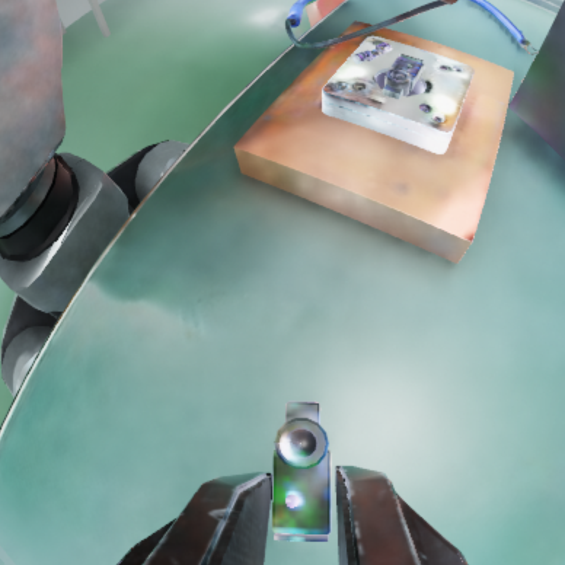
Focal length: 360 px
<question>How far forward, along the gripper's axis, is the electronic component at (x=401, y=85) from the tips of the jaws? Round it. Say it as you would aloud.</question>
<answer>Eight centimetres.</answer>
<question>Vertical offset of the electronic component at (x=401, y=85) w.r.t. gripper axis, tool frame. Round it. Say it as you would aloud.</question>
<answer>Up fourteen centimetres.</answer>
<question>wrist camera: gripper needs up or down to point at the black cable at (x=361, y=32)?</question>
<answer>Up.</answer>
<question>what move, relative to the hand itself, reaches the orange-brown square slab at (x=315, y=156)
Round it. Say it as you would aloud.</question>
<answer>Right zero centimetres; up eleven centimetres; forward eight centimetres.</answer>
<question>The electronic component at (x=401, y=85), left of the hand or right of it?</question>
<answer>Right.</answer>
